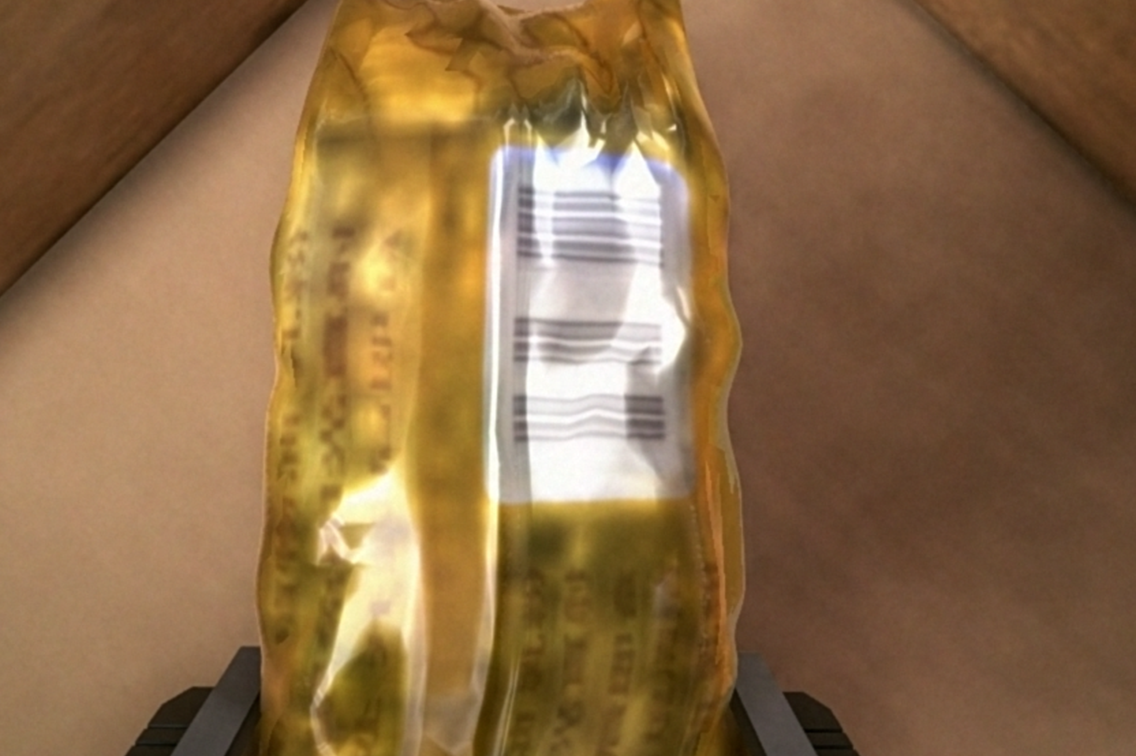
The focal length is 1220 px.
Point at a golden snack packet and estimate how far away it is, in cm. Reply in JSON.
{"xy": [572, 481], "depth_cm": 12.4}
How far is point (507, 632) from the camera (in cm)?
12.0
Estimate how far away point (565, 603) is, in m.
0.12
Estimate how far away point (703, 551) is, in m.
0.12
